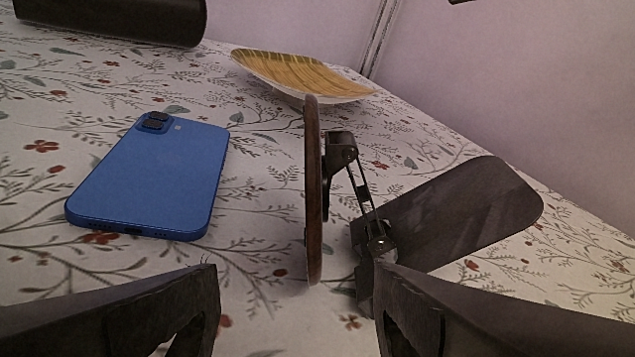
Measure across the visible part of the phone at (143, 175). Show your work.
Real size ≈ 7.2 cm
Edge pixels: (98, 164), (217, 193)
Apparent size = sqrt((217 - 98)^2 + (193 - 164)^2) = 122 px
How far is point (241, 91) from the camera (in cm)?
43.6
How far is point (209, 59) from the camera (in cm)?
52.4
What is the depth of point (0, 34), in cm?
36.5
